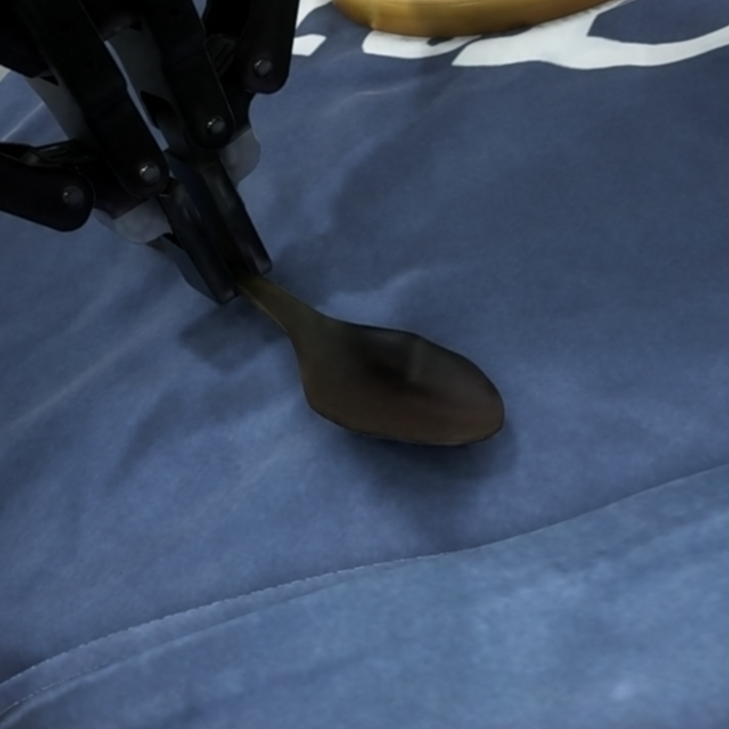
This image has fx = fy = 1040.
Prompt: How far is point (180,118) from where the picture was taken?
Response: The camera is 25.0 cm from point (180,118).

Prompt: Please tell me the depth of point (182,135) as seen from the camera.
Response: 25.7 cm.

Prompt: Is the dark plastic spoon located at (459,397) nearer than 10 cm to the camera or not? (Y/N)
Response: N

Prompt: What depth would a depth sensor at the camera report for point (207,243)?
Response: 26.5 cm.

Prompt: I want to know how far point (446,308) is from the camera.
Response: It's about 27.3 cm away.

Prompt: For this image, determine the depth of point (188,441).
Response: 26.4 cm or so.

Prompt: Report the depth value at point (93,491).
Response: It's 26.2 cm away.

